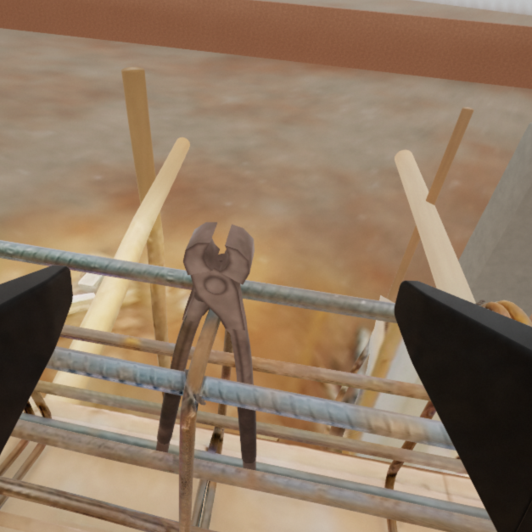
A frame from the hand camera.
- Identify the one nearer the gripper fingertips: the point at 125,382 or the point at 86,451.
- the point at 125,382
- how far do the fingers have to go forward to get to the rebar cage at 42,433
Answer in meters.
- Around 0.085 meters forward.
- What is the two-direction offset between the gripper axis and the rebar cage at 42,433? Answer in meters.
- Go 0.110 meters left and 0.142 meters down.
